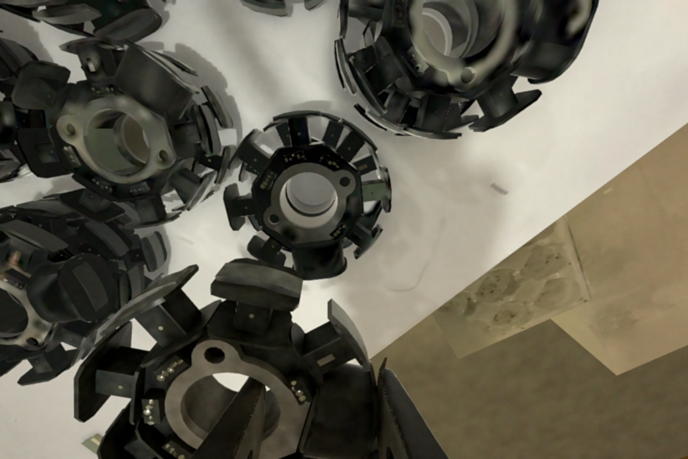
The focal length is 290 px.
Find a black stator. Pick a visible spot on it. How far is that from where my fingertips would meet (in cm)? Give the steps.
Where the fingertips would meet: at (322, 381), depth ≈ 9.4 cm
Black stator: at (184, 405), depth ≈ 8.7 cm
Ahead = object depth - fingertip depth = 8.7 - 9.4 = -0.7 cm
Right of the fingertips ≈ -4.1 cm
Down from the fingertips ≈ 0.4 cm
Total distance = √(ahead² + right² + down²) = √((-0.7)² + (-4.1)² + 0.4²) = 4.2 cm
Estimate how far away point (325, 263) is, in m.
0.153
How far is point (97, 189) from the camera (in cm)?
14.1
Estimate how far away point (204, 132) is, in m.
0.135
